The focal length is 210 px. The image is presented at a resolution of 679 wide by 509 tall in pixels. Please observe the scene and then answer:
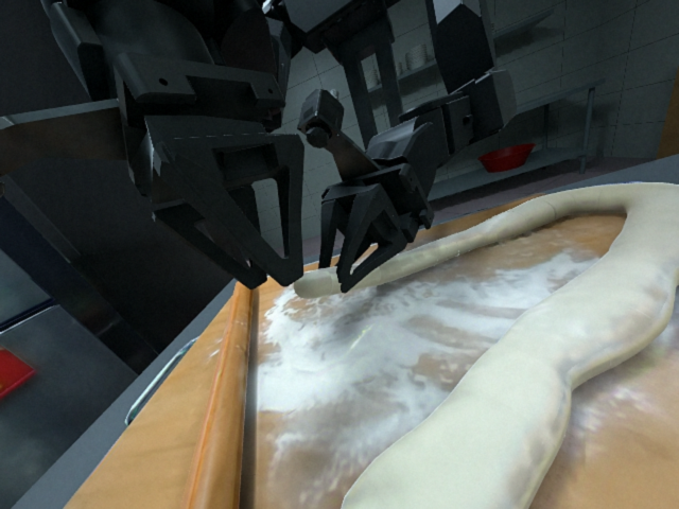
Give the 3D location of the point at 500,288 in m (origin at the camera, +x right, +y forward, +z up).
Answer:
(0.135, 0.180, -0.029)

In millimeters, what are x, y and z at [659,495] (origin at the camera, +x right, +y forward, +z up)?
(111, 75, -84)

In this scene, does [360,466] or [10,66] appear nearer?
[360,466]

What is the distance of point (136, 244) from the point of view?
32.94 inches

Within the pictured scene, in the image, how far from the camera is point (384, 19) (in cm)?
55.1

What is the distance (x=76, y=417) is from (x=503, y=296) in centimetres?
99.6

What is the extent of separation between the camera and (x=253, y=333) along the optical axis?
0.239 meters

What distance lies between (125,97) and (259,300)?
25.9 cm

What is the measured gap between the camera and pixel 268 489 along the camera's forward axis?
0.367 ft

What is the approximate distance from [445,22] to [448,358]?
58.0cm

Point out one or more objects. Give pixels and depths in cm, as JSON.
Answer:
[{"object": "wooden rolling pin", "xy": [210, 451], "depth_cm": 11.5}, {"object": "long cream dough rope", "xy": [488, 416], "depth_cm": 8.9}]

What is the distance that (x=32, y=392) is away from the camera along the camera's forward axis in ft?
1.682

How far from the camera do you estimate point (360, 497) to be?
82 mm

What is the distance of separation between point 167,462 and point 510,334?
23.0cm

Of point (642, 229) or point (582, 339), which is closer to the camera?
point (582, 339)

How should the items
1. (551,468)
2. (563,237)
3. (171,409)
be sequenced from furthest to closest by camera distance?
(563,237)
(171,409)
(551,468)

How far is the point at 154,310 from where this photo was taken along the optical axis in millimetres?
783

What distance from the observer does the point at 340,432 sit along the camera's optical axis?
0.125 meters
